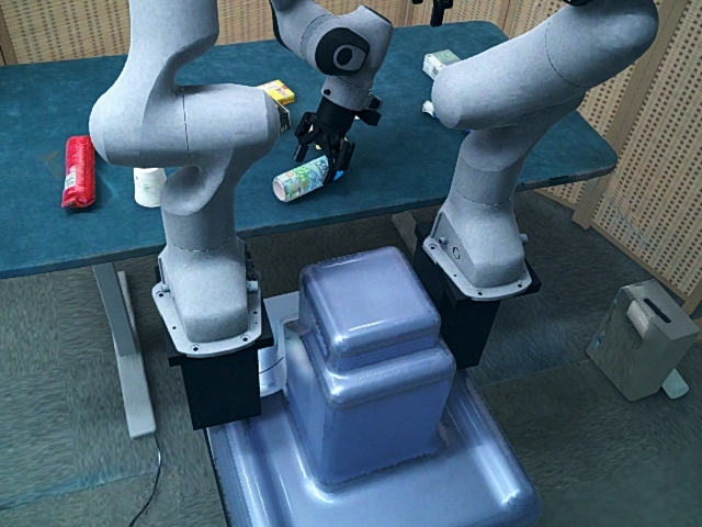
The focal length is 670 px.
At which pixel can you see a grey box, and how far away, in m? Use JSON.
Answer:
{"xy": [655, 329], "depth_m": 1.789}

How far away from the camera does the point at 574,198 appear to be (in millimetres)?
2446

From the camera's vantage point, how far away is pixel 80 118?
151.4 centimetres

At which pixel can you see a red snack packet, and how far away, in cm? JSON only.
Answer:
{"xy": [82, 188], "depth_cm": 129.0}

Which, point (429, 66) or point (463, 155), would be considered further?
point (429, 66)

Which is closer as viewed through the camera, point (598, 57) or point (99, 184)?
point (598, 57)

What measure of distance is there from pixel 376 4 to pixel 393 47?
82.6 centimetres

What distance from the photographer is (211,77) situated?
1666 mm

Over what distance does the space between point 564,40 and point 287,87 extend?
94.7cm

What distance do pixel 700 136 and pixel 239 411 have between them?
1.53 m

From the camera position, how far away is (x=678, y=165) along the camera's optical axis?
2.05 metres

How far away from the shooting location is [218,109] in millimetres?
892

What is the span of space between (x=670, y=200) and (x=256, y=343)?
1.58 meters

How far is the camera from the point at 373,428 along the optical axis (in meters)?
1.22

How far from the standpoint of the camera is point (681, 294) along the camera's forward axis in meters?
2.21

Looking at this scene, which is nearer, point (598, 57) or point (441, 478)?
point (598, 57)

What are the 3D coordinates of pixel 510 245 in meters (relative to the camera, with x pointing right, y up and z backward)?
(0.282, 0.032, -1.188)

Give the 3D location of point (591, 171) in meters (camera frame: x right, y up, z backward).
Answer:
(0.543, 0.207, -1.516)

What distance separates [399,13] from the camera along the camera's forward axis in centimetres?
263.9
